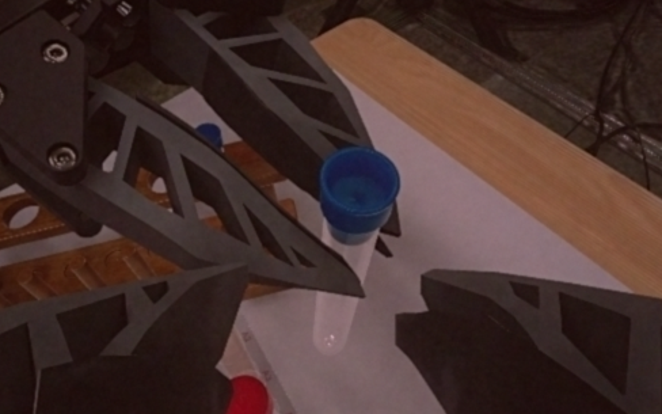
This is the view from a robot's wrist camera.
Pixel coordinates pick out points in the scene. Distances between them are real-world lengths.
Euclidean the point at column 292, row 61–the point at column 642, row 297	10.1 cm
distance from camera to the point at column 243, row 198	11.7 cm
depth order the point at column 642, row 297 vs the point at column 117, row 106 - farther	The point at column 117, row 106
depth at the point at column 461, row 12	151.8 cm
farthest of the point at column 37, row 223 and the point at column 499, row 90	The point at column 499, row 90
